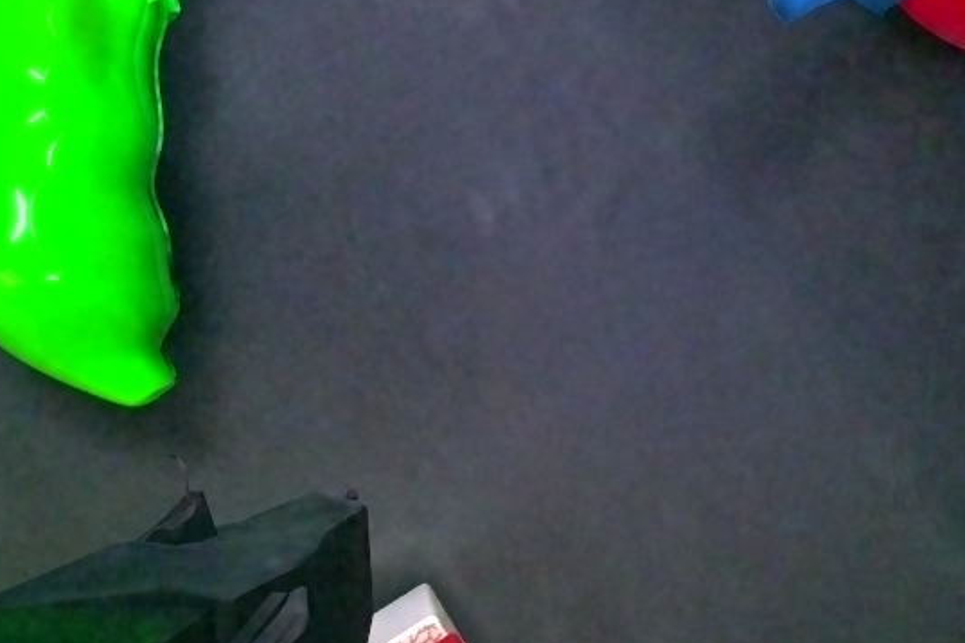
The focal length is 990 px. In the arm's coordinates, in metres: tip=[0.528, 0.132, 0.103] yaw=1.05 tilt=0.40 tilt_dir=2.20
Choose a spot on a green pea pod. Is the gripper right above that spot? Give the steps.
Green pea pod: pixel (17, 268)
Going straight down, the gripper lands at: (511, 405)
Offset right in the image ~ -0.075 m
Offset up in the image ~ 0.024 m
Image right, in the arm's axes = (cos(yaw), sin(yaw)) = (cos(1.05), sin(1.05)) = (0.498, 0.867)
Image up, in the arm's axes = (-sin(yaw), cos(yaw)) = (-0.867, 0.498)
Move = offset right * image right + offset up * image up = -0.075 * (0.498, 0.867) + 0.024 * (-0.867, 0.498) = (-0.058, -0.053) m
New position = tip + move = (0.528, 0.132) + (-0.058, -0.053) = (0.470, 0.079) m
Distance to move = sqrt((-0.058)**2 + (-0.053)**2) = 0.079 m
Lined up (within 0.02 m)? 0.079 >= 0.02, so no
